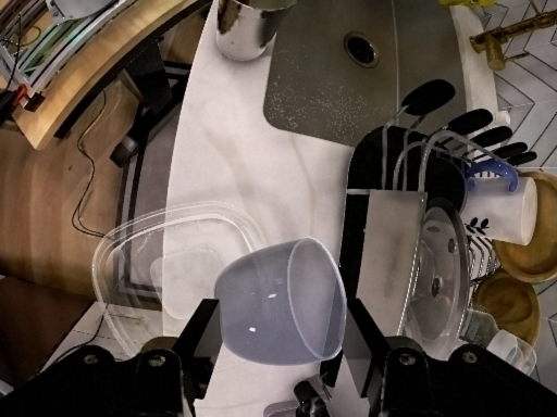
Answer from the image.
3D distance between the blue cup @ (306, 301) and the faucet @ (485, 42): 64.4 centimetres.
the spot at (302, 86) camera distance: 49.7 centimetres.
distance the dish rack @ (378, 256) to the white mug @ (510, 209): 18.1 centimetres.
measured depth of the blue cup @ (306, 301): 8.6 centimetres.
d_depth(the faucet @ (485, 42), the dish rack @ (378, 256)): 12.5 centimetres.
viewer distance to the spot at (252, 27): 16.4 centimetres.
